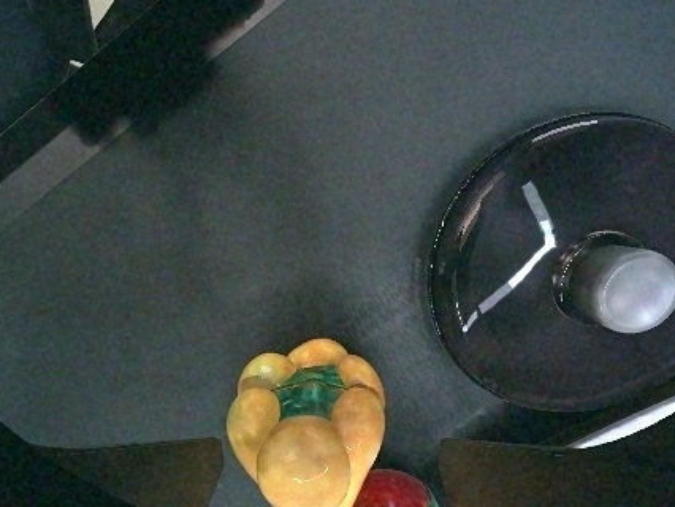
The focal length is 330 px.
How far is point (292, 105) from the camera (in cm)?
11.8
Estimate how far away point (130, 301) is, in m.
0.131
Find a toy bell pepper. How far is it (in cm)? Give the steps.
Pixel: (322, 363)
Endpoints: (247, 364), (377, 374)
Size in pixels = sqrt((377 - 247)^2 + (374 - 364)^2) = 130 px
True size ≈ 4.3 cm
Depth = focal length * true size / size in pixels = 330 * 4.3 / 130 = 10.9 cm
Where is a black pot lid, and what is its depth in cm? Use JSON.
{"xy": [617, 235], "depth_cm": 10.8}
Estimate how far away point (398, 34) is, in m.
0.114
